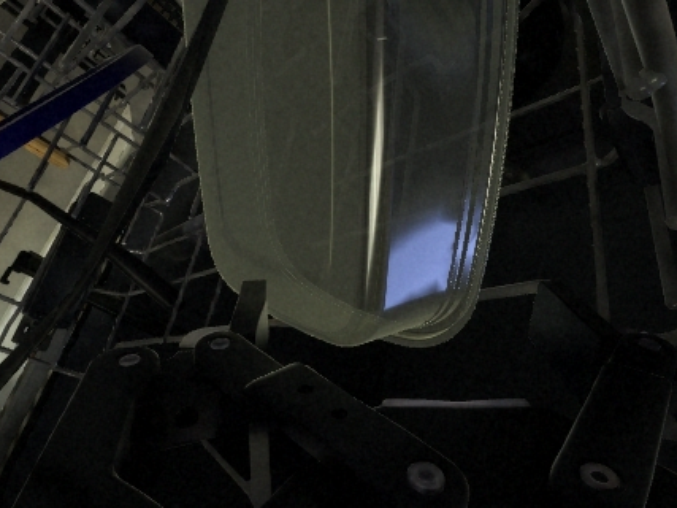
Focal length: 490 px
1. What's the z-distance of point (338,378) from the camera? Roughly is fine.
82 centimetres
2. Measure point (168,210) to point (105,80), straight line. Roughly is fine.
42 centimetres
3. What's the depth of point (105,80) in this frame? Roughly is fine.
22 centimetres
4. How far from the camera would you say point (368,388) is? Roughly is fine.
88 centimetres
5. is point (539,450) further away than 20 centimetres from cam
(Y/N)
N
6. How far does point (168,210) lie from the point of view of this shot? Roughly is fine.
63 centimetres
